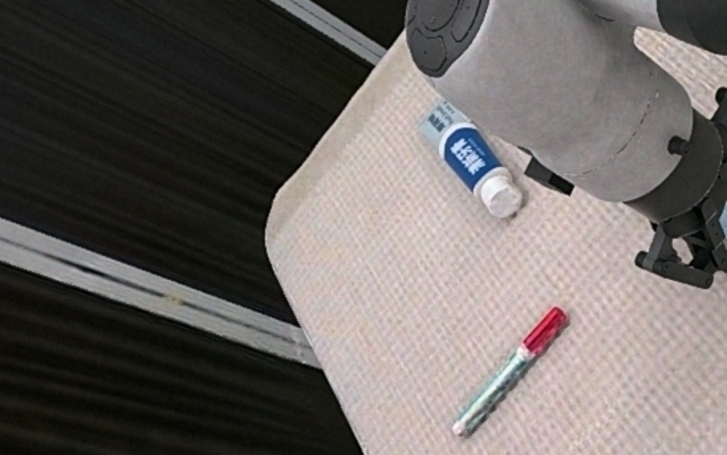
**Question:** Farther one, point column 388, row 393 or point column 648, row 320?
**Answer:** I think point column 388, row 393.

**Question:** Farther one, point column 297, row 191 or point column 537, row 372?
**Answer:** I think point column 297, row 191.

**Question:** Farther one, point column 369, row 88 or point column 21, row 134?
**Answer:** I think point column 21, row 134.

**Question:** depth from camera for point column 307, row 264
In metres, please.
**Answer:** That's 1.21 m.

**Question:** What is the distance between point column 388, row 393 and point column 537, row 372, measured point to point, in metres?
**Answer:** About 0.19 m apart.

